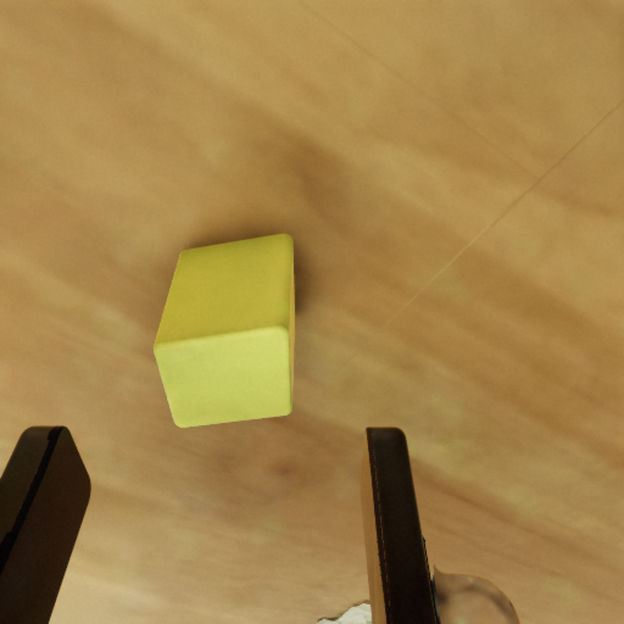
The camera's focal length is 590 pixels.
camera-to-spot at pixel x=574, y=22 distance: 4.4in.
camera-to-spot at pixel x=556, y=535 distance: 9.5in.
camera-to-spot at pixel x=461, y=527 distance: 9.3in.
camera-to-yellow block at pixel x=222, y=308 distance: 5.0in.
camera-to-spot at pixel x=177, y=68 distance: 4.7in.
